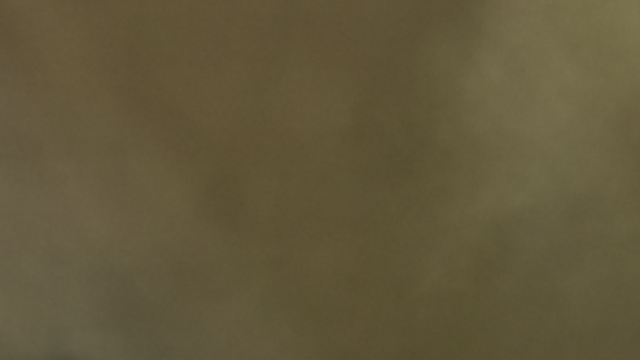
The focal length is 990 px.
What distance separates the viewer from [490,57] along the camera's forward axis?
0.254ft

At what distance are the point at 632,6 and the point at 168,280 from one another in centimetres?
4.1

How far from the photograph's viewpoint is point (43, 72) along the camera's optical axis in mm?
74

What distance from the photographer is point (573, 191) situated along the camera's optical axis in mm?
82

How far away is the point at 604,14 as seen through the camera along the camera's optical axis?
3.04 inches

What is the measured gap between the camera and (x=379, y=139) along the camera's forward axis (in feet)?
0.259

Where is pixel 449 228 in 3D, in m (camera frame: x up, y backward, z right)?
(-0.004, -0.082, 0.010)

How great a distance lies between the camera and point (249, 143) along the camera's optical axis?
0.255ft

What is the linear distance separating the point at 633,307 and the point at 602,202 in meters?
0.011

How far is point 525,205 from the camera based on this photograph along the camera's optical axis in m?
0.082

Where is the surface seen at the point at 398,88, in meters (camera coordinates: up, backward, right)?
(0.007, -0.078, 0.006)

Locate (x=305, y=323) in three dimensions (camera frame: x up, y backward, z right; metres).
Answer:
(-0.012, -0.084, -0.001)

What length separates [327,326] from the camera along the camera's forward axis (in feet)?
0.277

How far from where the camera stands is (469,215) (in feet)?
0.269
